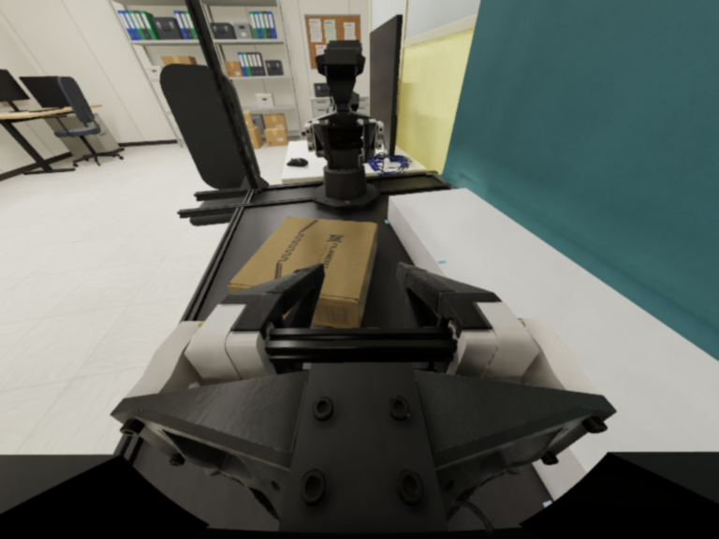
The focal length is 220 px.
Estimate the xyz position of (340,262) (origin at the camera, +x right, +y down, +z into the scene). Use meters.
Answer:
(-0.031, -0.011, 0.358)

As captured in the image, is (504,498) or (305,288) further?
(504,498)

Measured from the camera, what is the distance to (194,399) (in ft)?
0.205

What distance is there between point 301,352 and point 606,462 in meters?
0.085

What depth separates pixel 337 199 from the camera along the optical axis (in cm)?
65.1

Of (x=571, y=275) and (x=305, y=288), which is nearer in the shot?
(x=305, y=288)

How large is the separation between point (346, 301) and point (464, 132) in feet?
2.190

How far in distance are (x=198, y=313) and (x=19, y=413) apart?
1397 mm

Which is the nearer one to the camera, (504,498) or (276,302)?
(276,302)

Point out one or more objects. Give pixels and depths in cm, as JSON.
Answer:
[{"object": "desk monitor", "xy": [383, 45], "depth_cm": 99.1}]

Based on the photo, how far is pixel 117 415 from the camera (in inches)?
2.58

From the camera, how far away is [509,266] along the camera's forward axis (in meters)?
0.348

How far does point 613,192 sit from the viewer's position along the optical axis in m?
0.344

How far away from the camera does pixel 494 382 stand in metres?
0.063

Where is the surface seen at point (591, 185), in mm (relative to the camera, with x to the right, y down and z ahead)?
(390, -141, 371)

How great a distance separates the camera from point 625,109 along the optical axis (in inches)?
12.52

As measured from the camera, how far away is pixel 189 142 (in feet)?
3.861

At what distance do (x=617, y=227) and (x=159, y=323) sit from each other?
1.834 m
